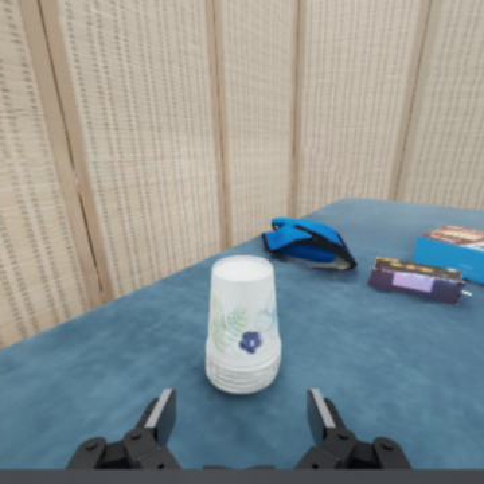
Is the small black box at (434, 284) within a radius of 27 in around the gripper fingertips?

Yes

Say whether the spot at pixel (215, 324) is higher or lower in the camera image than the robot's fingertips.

Higher

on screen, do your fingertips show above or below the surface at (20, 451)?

Above

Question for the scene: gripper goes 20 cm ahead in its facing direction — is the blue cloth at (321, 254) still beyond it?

Yes

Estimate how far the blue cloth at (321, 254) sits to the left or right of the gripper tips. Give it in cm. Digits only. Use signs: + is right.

13.3

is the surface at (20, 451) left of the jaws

Yes

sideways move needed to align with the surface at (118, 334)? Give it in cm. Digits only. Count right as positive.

-14.3

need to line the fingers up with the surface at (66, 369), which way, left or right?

left

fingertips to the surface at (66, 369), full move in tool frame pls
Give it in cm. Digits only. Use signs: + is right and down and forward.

-17.1, 2.0, 7.8

